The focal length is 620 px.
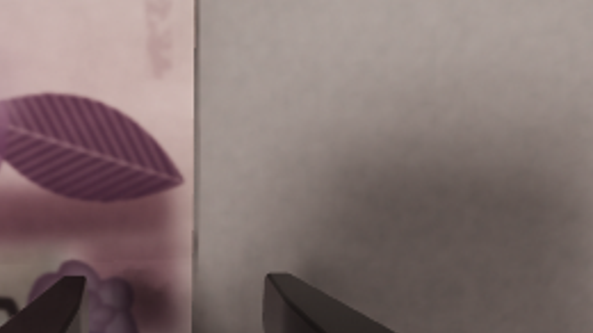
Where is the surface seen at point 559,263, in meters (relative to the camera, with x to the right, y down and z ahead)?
(0.054, 0.020, 0.155)

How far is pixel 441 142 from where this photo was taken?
0.451 ft

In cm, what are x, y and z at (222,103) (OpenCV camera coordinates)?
(-1.5, -1.2, 12.1)

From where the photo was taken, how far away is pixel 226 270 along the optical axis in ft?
0.433

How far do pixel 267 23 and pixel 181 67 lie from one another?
0.73 inches

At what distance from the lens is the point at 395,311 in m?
0.147

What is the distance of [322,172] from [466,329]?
0.169 feet

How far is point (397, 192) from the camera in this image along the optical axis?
138 mm

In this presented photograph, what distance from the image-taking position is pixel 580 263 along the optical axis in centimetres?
15.7

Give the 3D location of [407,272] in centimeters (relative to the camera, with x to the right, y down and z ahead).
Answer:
(2.2, 2.2, 14.5)

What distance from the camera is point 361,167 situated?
13.4 centimetres

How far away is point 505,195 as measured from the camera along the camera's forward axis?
14.6 centimetres

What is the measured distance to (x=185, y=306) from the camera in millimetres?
130

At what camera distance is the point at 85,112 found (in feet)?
0.363
